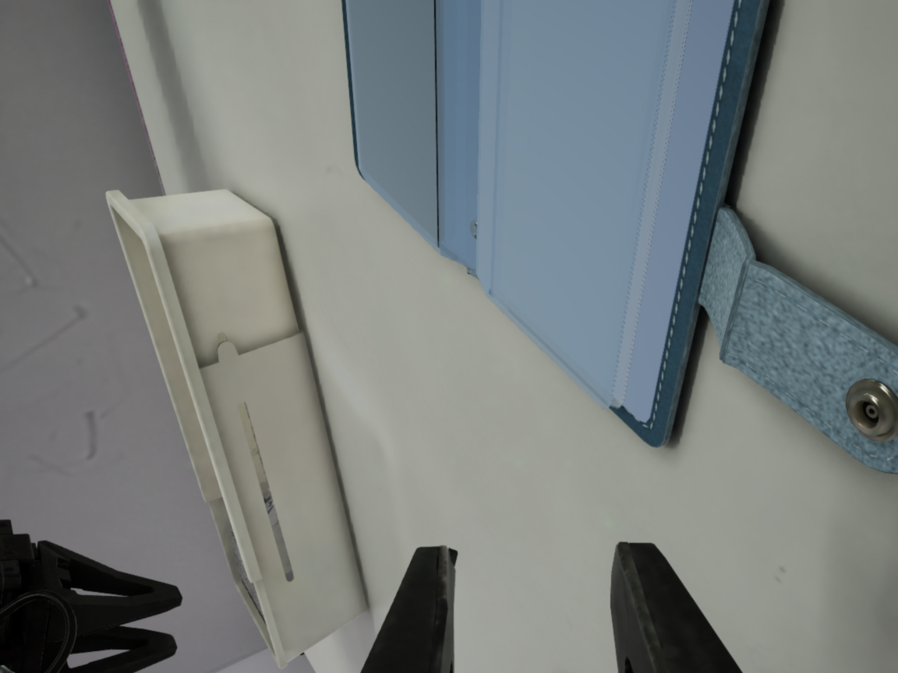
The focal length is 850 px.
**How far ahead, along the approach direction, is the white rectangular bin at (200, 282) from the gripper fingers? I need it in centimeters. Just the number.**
26

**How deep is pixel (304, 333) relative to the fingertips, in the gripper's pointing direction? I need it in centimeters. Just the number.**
28

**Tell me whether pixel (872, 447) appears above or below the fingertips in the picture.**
Above.

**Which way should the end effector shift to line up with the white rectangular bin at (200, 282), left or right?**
left

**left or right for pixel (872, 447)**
right

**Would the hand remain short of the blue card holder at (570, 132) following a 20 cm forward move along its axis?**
No.

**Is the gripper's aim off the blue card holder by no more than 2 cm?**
No.

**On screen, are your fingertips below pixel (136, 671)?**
No.

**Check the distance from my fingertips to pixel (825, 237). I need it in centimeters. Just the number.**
7

